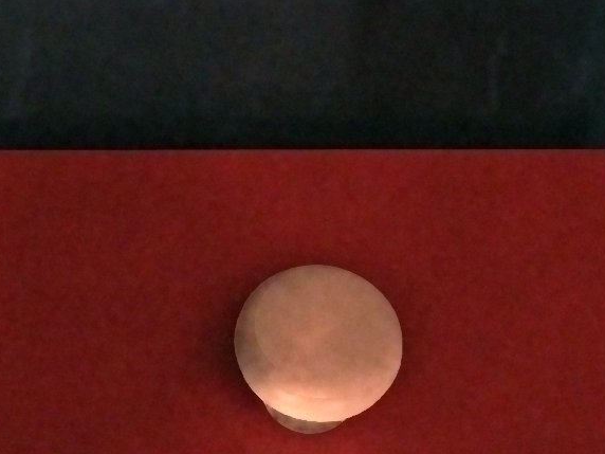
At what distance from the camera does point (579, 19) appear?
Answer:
Around 17.9 cm
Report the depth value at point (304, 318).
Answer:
Around 14.8 cm
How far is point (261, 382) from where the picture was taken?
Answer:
Around 14.6 cm
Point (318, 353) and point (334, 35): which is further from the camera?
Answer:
Point (334, 35)
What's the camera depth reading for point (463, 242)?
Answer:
Around 18.3 cm
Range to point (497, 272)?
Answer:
Around 18.0 cm
